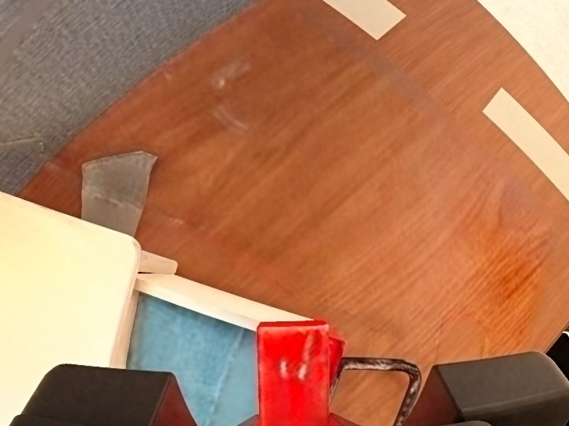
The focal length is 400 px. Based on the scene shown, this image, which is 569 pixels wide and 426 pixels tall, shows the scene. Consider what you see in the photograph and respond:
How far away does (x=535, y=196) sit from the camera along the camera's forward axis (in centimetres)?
28.2

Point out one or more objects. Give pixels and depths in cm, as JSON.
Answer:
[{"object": "red block", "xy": [280, 343], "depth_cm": 14.1}, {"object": "white drawer cabinet", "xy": [19, 295], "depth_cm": 17.0}]

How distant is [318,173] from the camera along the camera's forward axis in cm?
28.3

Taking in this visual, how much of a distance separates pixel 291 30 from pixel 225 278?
203 millimetres

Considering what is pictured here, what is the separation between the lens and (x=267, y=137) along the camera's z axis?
287 mm

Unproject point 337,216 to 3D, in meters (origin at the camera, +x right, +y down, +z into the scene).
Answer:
(0.038, 0.003, 0.278)

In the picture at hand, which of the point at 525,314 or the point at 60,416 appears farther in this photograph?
the point at 525,314

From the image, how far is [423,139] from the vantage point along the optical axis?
288 mm

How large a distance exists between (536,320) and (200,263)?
10.60 inches

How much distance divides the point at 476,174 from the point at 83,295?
28.1 centimetres

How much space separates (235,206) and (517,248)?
22.3cm

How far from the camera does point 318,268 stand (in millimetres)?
273

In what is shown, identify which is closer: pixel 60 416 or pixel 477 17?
pixel 60 416

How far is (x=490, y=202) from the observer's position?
0.28 metres

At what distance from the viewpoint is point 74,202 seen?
0.915 feet

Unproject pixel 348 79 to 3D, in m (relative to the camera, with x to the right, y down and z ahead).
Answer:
(0.050, -0.105, 0.294)

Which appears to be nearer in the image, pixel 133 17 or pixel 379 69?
pixel 133 17

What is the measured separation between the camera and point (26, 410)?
0.125 feet
